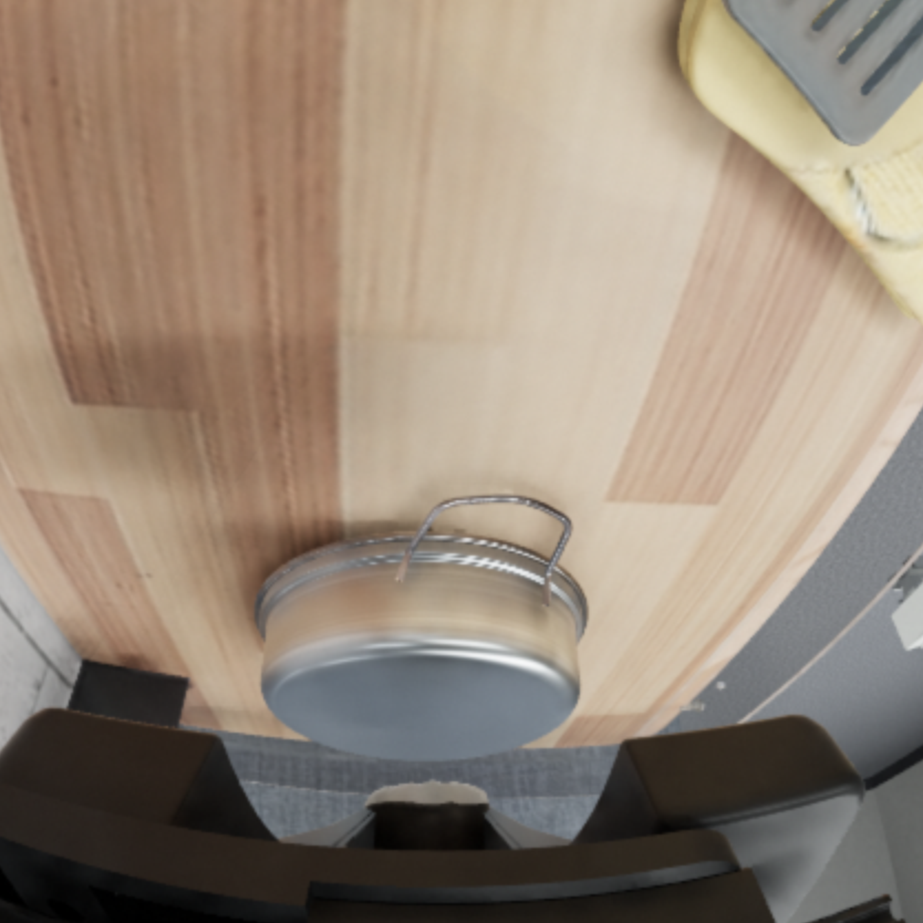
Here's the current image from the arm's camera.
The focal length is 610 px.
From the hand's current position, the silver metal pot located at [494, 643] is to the right.
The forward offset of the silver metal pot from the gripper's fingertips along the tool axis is 0.3 in.
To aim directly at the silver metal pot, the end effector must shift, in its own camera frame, up.
